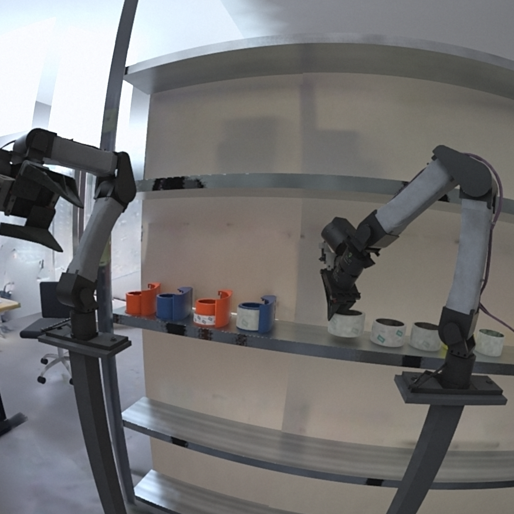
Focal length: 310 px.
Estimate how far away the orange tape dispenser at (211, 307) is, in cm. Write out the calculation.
Real size ~ 10.2 cm
Endpoints: (195, 307), (231, 308)
Size in the image = sqrt((231 - 195)**2 + (308 - 307)**2) = 36 px
Distance from the camera = focal length * real size / size in the image = 310 * 10.2 / 36 = 87.8 cm
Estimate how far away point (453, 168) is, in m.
0.403
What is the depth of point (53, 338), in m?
0.654
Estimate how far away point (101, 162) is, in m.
0.614
